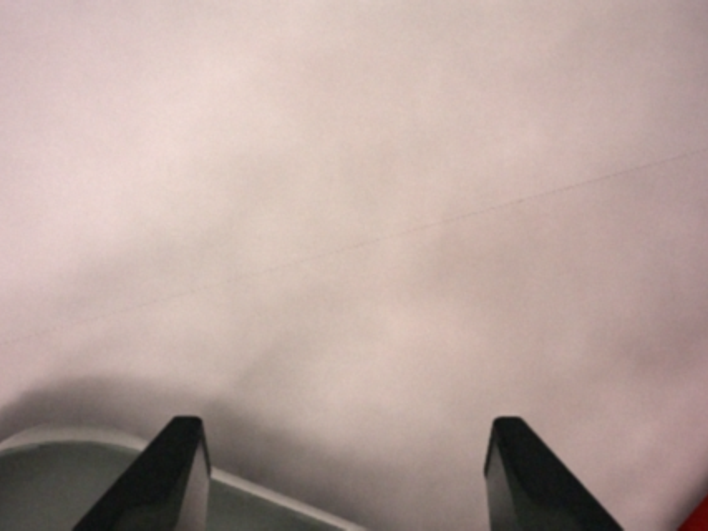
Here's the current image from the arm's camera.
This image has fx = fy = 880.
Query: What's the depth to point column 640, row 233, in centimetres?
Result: Estimated at 19.7 centimetres.
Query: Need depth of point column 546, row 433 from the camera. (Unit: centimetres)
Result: Its depth is about 21.5 centimetres.
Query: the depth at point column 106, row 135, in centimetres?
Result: 16.3 centimetres from the camera.
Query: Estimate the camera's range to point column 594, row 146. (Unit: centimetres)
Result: Approximately 18.6 centimetres.
